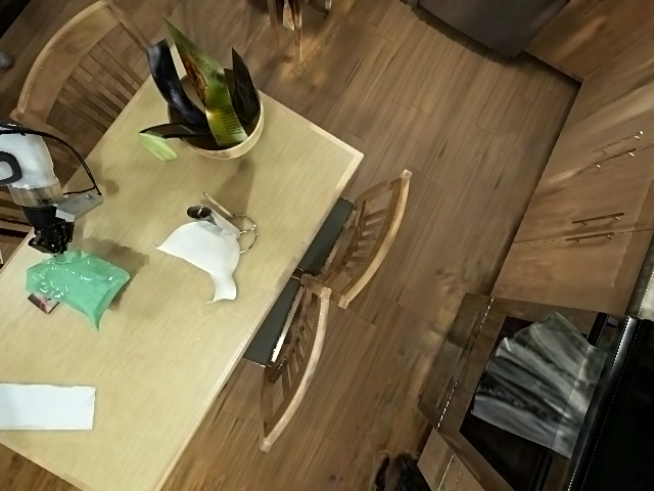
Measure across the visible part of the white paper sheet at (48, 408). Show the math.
Physical size: about 12.3 cm
Endpoints: (48, 384), (48, 429)
Size in the image = 429 - 384 = 45 px
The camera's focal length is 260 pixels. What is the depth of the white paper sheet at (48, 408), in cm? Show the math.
Depth = focal length * physical size / size in the image = 260 * 12.3 / 45 = 71.1 cm
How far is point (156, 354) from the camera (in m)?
0.78
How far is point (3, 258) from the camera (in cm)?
147.1
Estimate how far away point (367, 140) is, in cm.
170.4
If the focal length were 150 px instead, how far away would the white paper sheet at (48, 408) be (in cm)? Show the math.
Depth = focal length * physical size / size in the image = 150 * 12.3 / 45 = 41.0 cm
